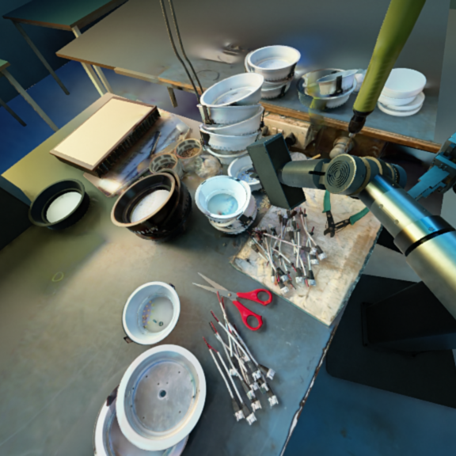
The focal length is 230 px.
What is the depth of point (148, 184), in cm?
59.5
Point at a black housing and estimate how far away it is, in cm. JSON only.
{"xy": [55, 199], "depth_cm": 72.9}
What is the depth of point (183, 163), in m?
0.686
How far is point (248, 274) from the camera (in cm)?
51.8
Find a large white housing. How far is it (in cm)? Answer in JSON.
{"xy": [145, 412], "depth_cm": 37.9}
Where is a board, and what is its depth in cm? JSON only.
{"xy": [342, 271], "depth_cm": 48.9}
